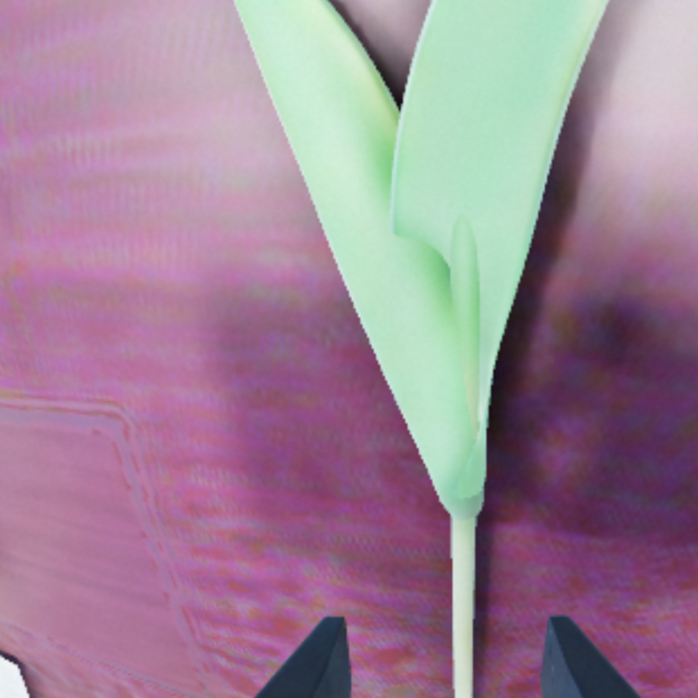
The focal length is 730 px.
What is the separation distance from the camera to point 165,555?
0.188 m

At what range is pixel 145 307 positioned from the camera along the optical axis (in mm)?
144

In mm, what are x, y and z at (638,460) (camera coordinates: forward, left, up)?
(126, -53, -20)

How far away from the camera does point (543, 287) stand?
115mm

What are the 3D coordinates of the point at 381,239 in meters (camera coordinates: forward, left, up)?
(0.104, -0.005, 0.016)

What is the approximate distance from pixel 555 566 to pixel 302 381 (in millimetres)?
66

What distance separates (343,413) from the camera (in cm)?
14.2

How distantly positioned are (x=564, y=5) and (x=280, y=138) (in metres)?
0.055

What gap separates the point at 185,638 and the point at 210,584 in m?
0.036

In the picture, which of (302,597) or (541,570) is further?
(302,597)

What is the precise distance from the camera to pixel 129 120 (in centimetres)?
12.3

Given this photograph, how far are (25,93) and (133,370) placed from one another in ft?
0.205

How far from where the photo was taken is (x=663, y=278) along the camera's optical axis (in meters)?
0.107

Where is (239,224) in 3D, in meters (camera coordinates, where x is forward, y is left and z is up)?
(0.127, 0.019, 0.022)

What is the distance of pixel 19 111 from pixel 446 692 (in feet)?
0.577

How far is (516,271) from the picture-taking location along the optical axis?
0.099 meters

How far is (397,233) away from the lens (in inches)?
4.03

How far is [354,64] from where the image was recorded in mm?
97

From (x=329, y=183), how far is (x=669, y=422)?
0.071m
